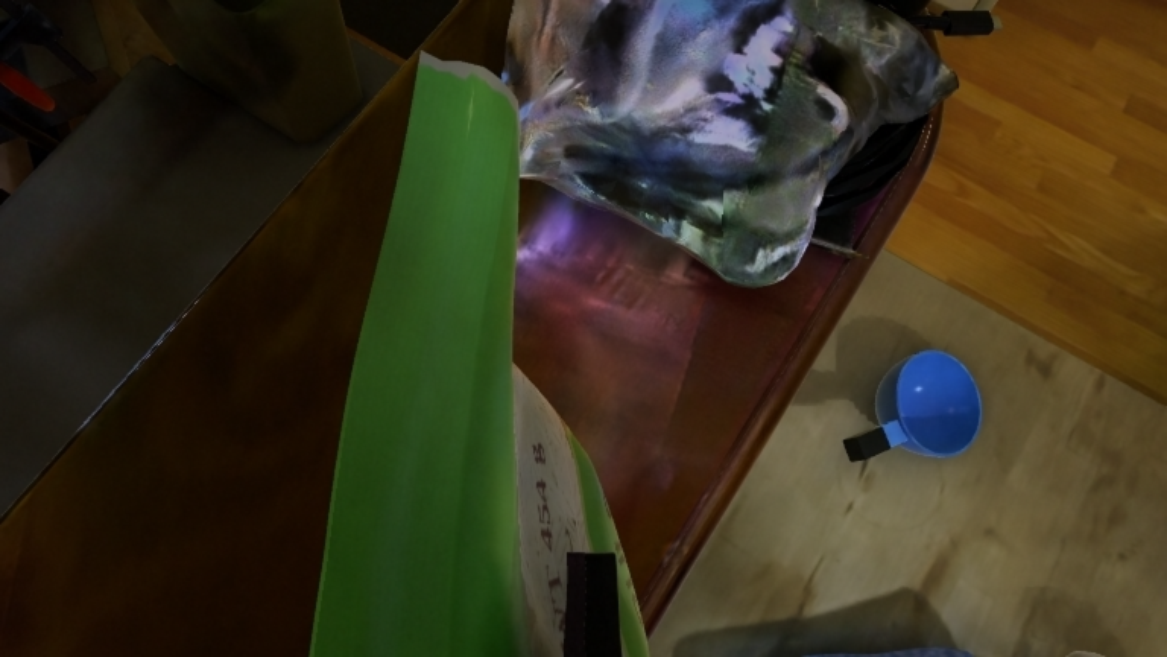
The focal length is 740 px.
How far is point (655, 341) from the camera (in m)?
0.360
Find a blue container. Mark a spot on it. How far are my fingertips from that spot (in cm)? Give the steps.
Where the fingertips would meet: at (498, 596), depth: about 11.0 cm
Blue container: at (935, 415), depth: about 49.8 cm
Ahead = object depth - fingertip depth = 49.8 - 11.0 = 38.8 cm
Right of the fingertips: about 24.9 cm
Down from the fingertips: about 1.9 cm
Total distance = sqrt(ahead^2 + right^2 + down^2) = sqrt(38.8^2 + 24.9^2 + 1.9^2) = 46.1 cm
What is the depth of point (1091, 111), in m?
1.614
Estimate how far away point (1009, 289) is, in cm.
148.4
